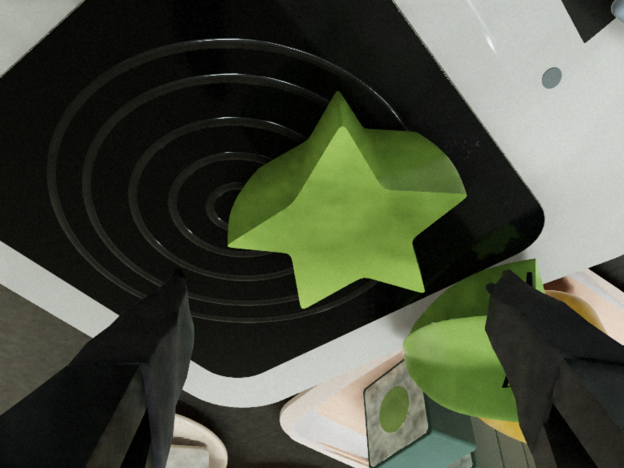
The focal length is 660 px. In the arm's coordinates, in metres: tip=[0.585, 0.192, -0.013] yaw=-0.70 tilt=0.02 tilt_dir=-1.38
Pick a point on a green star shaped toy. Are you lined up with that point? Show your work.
Green star shaped toy: at (315, 201)
Going straight down, the gripper lands at: (335, 248)
Gap right in the picture ~ -0.004 m
Gap up in the picture ~ 0.012 m
Picture right, in the arm's axes = (cos(yaw), sin(yaw)) = (cos(-0.70), sin(-0.70)) = (0.765, -0.644)
Picture up, in the arm's axes = (-sin(yaw), cos(yaw)) = (0.644, 0.765)
Move = gap right * picture right + gap up * picture up = -0.004 * (0.765, -0.644) + 0.012 * (0.644, 0.765) = (0.005, 0.012) m
Goal = tip + move = (0.585, 0.192) + (0.005, 0.012) = (0.590, 0.204) m
Length of the move = sqrt(0.005**2 + 0.012**2) = 0.013 m
Lined up (within 0.02 m)? 0.013 < 0.02, so yes
